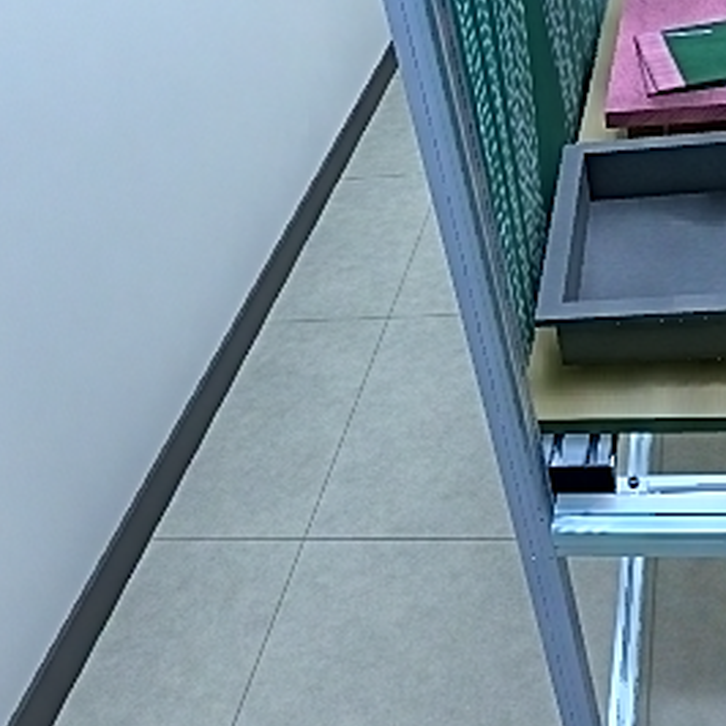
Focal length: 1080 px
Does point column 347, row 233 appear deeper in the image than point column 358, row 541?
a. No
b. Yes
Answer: b
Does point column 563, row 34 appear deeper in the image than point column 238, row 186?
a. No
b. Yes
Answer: a
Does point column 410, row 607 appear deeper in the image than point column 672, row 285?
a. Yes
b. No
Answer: a
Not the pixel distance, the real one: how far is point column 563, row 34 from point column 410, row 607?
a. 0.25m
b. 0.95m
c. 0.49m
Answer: b
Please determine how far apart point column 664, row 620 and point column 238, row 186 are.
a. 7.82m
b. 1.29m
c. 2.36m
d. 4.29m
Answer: b
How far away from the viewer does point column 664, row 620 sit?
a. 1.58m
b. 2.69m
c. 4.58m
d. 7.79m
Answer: a
